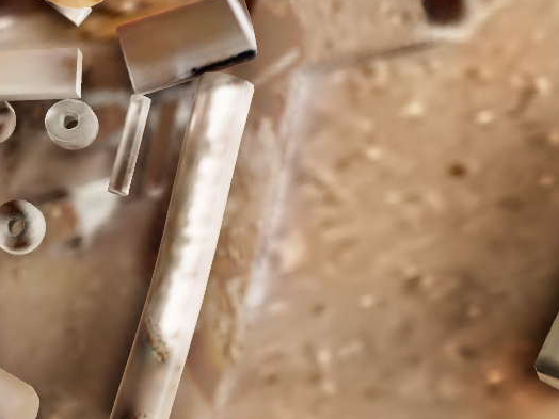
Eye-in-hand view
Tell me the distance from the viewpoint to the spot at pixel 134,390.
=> about 14.4 centimeters
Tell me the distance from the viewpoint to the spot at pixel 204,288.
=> about 15.2 centimeters
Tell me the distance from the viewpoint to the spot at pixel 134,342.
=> about 14.9 centimeters
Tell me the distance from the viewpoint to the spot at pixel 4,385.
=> about 12.7 centimeters
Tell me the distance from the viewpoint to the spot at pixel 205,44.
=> about 15.4 centimeters
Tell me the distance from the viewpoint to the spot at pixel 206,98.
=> about 15.5 centimeters
